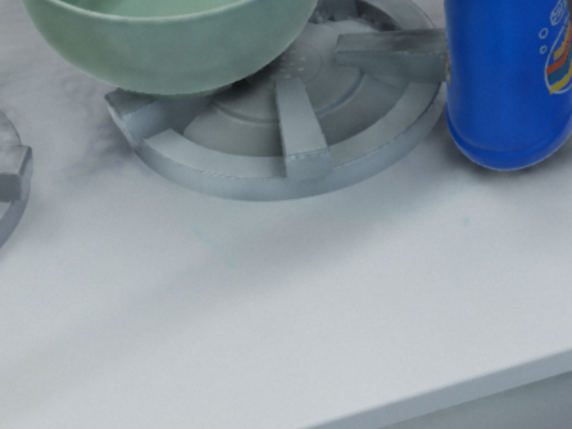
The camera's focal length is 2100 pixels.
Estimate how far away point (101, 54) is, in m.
0.75
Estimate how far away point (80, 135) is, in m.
0.82
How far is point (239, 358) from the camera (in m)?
0.73
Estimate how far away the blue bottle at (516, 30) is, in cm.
80.6
